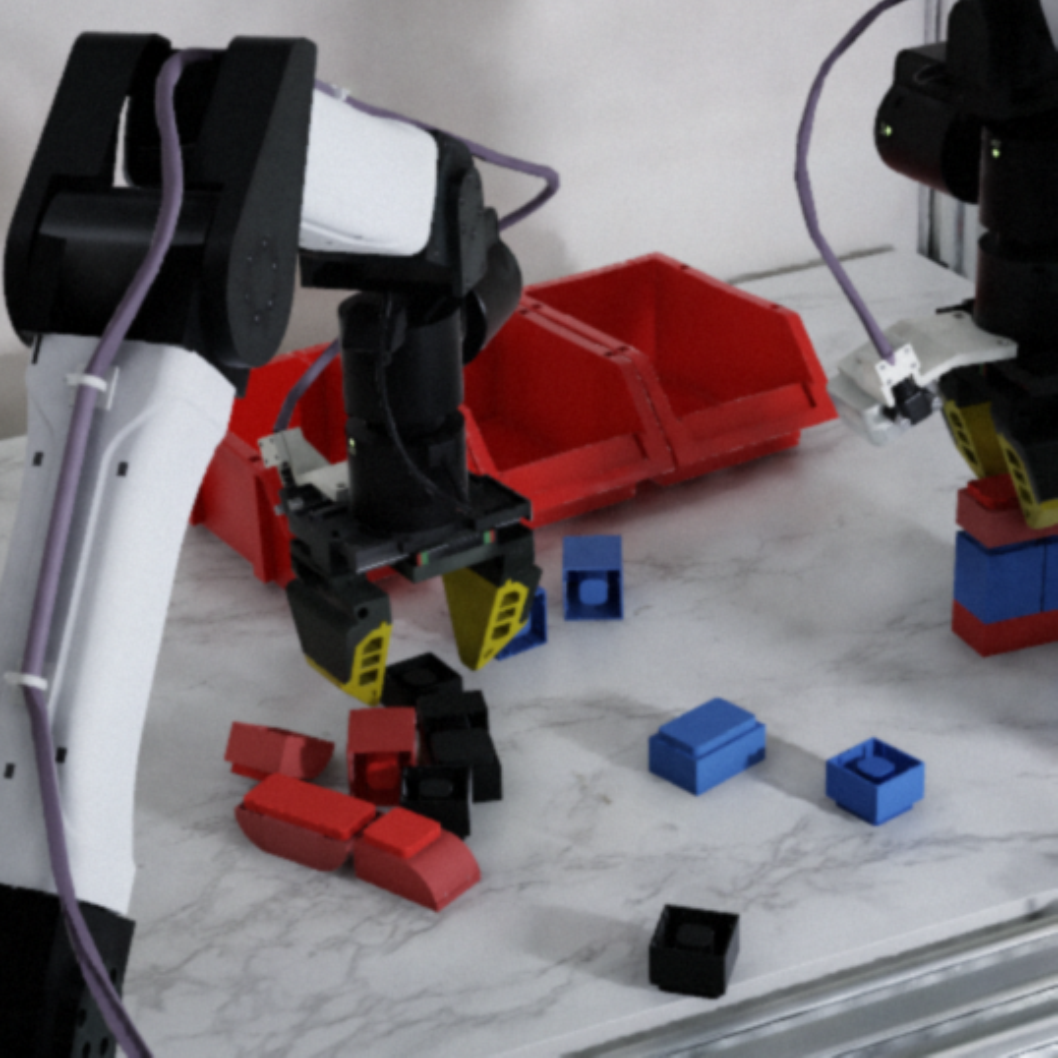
The breadth of the blue square toy brick at (883, 783) is about 0.04 m.
The width across the red toy brick at (441, 856) works out to 0.04 m.
The physical length of the red toy brick at (441, 856) comes to roughly 0.05 m.
